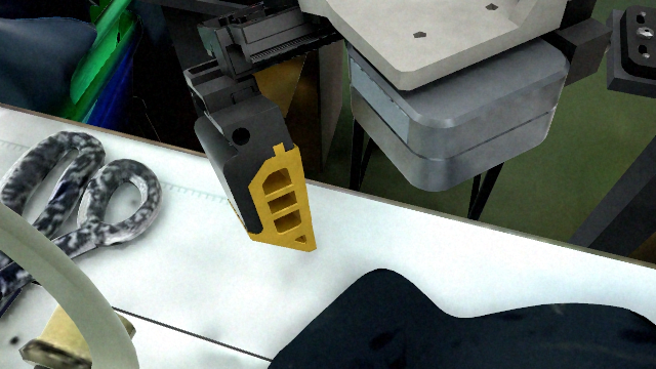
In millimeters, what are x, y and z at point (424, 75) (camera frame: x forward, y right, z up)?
(106, 21, 23)

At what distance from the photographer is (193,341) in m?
0.267

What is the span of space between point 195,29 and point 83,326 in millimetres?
431

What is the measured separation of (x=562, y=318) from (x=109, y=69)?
2.050 feet

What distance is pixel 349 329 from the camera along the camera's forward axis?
0.856 feet

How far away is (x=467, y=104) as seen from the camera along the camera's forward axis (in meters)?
0.107

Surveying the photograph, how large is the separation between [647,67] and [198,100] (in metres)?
0.312

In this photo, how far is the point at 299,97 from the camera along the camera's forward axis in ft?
3.509

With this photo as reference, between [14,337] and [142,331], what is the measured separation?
0.069m

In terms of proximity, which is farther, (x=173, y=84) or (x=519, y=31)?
(x=173, y=84)

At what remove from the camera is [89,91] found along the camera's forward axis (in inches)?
24.99

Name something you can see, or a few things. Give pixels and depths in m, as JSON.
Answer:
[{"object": "scissors", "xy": [152, 201], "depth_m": 0.302}, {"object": "blue plastic basket", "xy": [114, 110], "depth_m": 0.737}]

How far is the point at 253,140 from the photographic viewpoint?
161mm

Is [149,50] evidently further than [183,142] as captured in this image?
No

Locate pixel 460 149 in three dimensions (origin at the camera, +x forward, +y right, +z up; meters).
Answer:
(0.111, 0.030, 0.008)

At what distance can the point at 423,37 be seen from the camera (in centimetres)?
11.1

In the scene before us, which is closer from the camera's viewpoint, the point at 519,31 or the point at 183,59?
the point at 519,31

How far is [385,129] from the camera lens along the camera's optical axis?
0.123 meters
